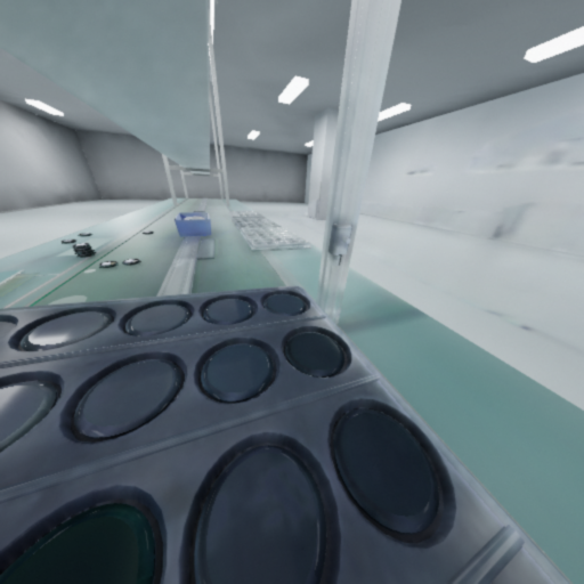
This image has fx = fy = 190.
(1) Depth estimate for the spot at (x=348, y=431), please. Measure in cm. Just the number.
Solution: 9.4
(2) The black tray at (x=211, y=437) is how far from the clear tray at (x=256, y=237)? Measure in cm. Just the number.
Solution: 91.9
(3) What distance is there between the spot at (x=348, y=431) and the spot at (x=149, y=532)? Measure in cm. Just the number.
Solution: 8.1
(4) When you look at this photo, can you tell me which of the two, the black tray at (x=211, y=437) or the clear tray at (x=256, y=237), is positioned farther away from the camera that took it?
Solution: clear tray
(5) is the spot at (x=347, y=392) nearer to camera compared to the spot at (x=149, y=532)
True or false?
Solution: false
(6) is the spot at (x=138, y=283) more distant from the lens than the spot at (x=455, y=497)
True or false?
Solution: true
